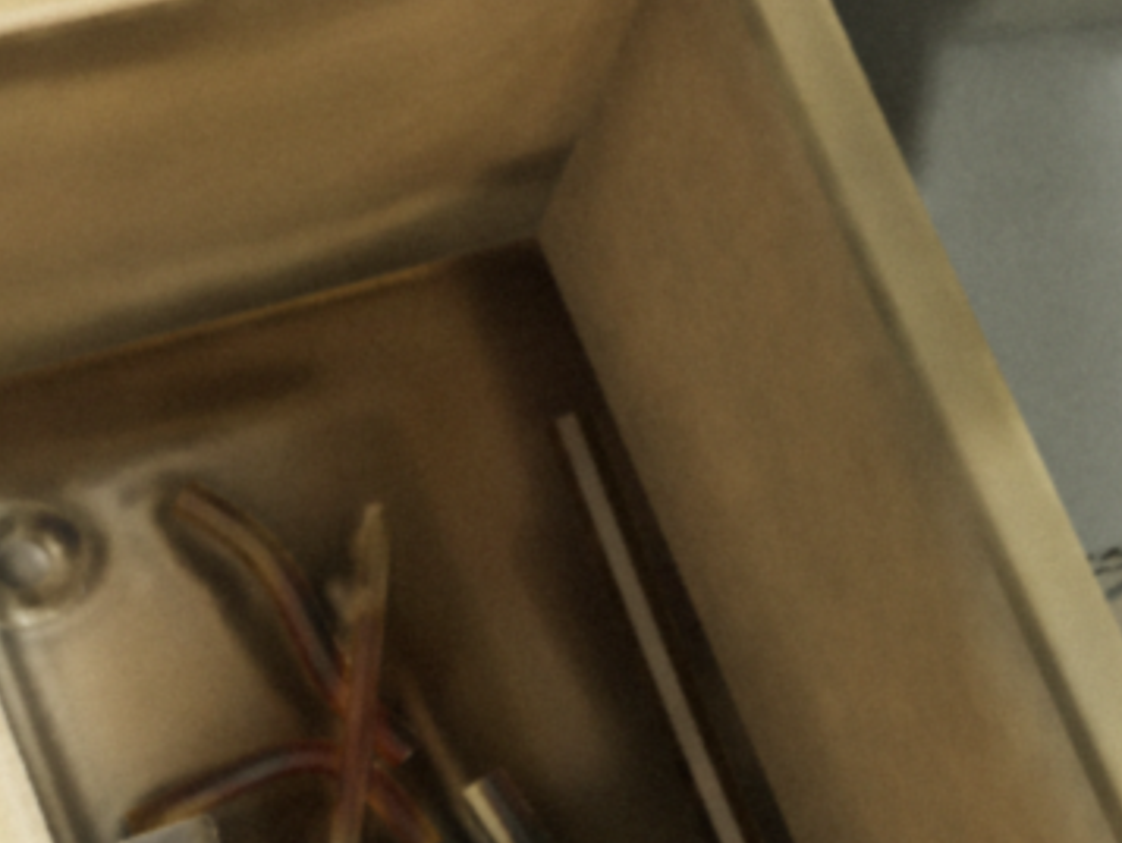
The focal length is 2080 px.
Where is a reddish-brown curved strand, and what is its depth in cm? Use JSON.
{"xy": [290, 608], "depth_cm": 25.7}
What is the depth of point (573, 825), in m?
0.265
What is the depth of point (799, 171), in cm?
20.9
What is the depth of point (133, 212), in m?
0.230
